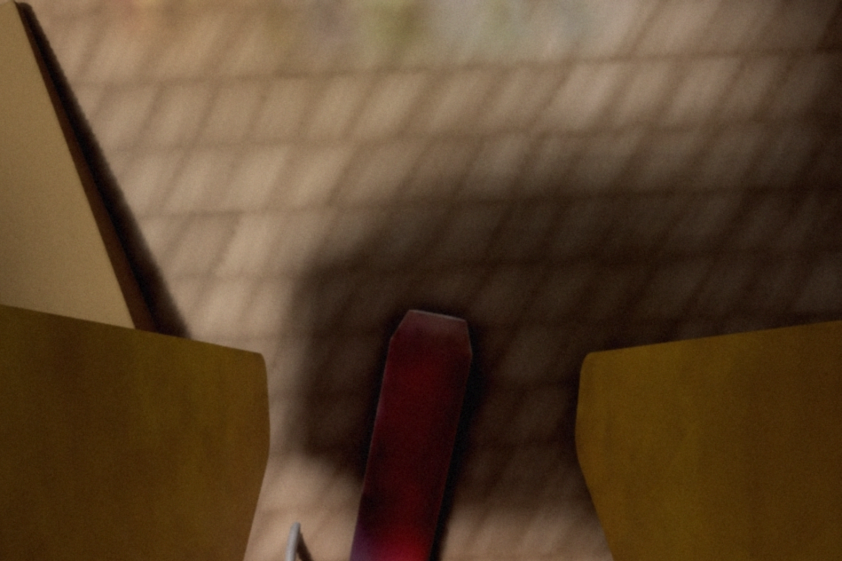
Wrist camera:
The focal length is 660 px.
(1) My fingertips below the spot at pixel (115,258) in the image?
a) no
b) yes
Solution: b
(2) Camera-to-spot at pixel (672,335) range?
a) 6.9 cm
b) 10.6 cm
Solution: b
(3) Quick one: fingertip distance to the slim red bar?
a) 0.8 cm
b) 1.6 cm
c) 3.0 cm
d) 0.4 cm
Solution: c
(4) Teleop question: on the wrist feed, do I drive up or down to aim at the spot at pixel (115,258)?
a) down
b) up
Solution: b
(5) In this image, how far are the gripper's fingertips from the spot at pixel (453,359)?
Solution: 1.1 cm
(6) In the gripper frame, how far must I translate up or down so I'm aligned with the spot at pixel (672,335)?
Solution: up: 0.4 cm
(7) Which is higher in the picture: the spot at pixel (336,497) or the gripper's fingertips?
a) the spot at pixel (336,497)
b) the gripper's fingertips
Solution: b
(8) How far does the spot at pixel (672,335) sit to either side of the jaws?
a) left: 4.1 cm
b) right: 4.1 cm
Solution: b
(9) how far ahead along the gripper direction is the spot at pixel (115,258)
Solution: 1.5 cm
